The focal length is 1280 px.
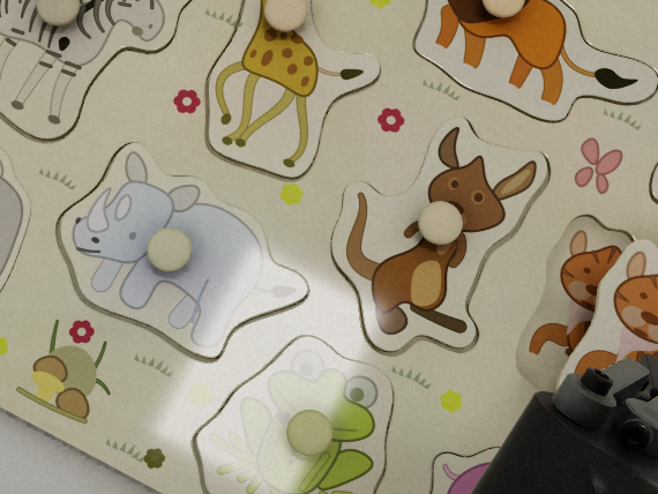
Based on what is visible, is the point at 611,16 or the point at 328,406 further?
the point at 611,16

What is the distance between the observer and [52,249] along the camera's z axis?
1.216 ft

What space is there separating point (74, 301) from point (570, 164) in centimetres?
15.3

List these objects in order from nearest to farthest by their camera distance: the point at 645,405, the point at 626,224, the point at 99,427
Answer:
the point at 645,405
the point at 99,427
the point at 626,224

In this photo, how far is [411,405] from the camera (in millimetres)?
367

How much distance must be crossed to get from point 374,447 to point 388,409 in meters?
0.012

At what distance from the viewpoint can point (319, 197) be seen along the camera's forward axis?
0.380 metres

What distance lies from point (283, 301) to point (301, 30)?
0.085m

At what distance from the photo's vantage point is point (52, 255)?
37.0cm

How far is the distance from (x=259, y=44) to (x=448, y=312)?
0.100 metres

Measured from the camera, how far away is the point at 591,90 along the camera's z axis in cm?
39.3

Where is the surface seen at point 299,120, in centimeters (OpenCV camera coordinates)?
(-0.9, -3.8, 38.5)

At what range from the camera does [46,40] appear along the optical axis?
1.267 feet

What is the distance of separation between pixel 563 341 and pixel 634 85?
0.082 meters

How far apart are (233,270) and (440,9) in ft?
0.340

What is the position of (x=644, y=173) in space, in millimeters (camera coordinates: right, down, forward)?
(94, -22, 388)

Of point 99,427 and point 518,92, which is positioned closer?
point 99,427

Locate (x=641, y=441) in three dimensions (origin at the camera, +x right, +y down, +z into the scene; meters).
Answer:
(0.055, 0.034, 0.226)

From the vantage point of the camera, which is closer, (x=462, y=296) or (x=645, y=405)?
(x=645, y=405)

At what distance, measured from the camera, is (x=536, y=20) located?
1.305 feet

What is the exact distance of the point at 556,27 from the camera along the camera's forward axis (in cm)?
39.8

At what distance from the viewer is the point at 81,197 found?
1.231ft

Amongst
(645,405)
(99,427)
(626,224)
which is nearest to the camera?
(645,405)
